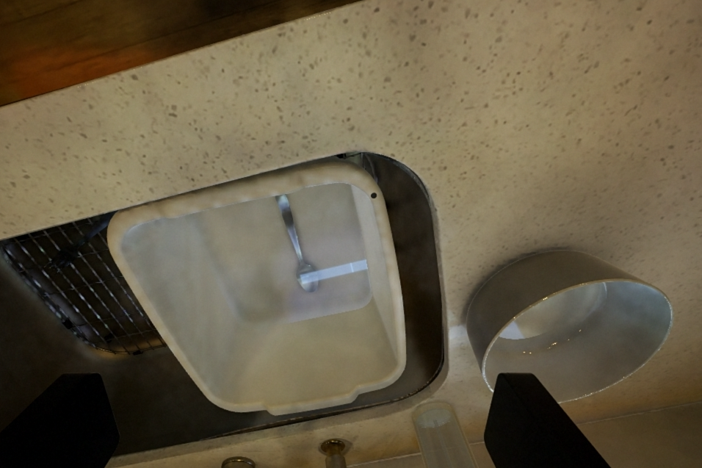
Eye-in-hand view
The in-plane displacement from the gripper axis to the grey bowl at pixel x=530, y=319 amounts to 24.9 cm right and 16.4 cm down.
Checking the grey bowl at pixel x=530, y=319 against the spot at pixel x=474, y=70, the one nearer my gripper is the spot at pixel x=474, y=70.
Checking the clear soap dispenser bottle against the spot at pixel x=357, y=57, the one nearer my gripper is the spot at pixel x=357, y=57.
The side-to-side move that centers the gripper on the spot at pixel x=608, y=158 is 26.1 cm right.
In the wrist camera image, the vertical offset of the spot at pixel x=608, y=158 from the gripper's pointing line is 2.8 cm up.
